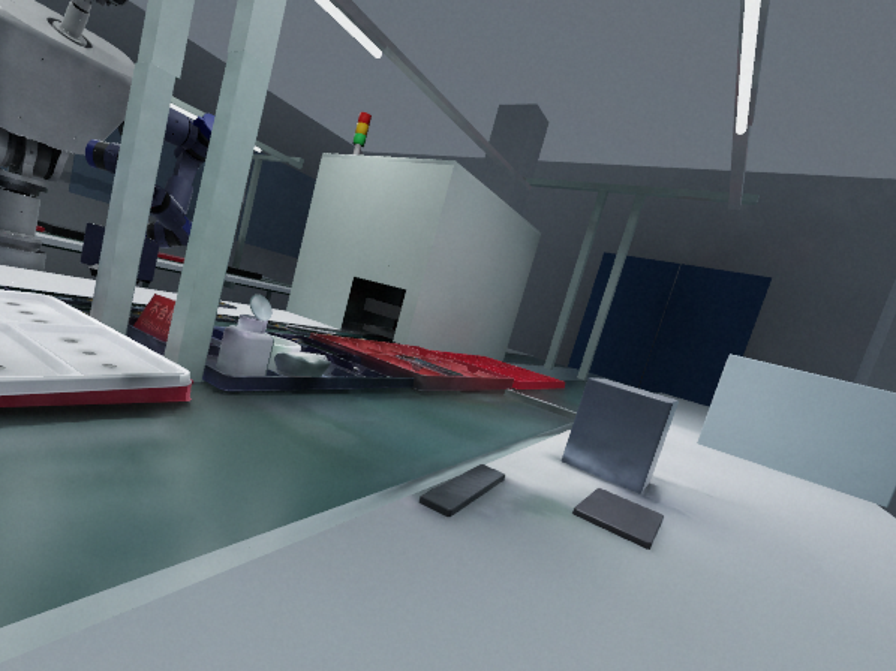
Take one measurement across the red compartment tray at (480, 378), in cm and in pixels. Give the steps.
Physical size ≈ 46.5 cm
Edge pixels: (311, 332), (482, 389)
Size in pixels = sqrt((482 - 311)^2 + (389 - 332)^2) = 180 px
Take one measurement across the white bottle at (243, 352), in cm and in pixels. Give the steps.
Physical size ≈ 7.1 cm
Edge pixels: (220, 347), (269, 358)
Size in pixels = sqrt((269 - 220)^2 + (358 - 347)^2) = 50 px
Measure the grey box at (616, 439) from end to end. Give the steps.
Physical size ≈ 13.6 cm
Edge pixels: (603, 478), (634, 388)
Size in pixels = sqrt((634 - 603)^2 + (478 - 388)^2) = 95 px
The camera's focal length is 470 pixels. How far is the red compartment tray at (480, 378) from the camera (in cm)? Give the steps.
Depth = focal length * physical size / size in pixels = 470 * 46.5 / 180 = 121.4 cm
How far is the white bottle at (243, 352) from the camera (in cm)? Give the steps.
Depth = focal length * physical size / size in pixels = 470 * 7.1 / 50 = 66.7 cm
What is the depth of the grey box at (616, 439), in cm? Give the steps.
Depth = focal length * physical size / size in pixels = 470 * 13.6 / 95 = 67.3 cm
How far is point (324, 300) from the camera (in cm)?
184.4
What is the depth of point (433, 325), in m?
1.733
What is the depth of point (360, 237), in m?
1.753
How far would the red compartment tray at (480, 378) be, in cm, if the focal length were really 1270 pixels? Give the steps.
Depth = focal length * physical size / size in pixels = 1270 * 46.5 / 180 = 328.1 cm
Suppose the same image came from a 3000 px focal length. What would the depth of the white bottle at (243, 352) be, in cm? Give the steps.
Depth = focal length * physical size / size in pixels = 3000 * 7.1 / 50 = 426.0 cm
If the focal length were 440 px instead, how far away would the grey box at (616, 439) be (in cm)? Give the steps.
Depth = focal length * physical size / size in pixels = 440 * 13.6 / 95 = 63.0 cm
